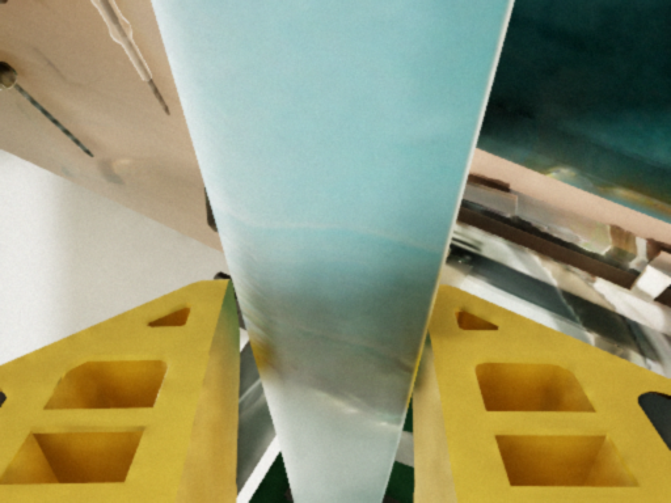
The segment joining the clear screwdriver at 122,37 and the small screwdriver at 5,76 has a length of 117 millimeters.
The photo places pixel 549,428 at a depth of 71 millimeters.
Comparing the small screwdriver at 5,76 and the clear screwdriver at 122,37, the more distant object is the small screwdriver.
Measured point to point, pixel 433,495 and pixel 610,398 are 21 millimeters apart.
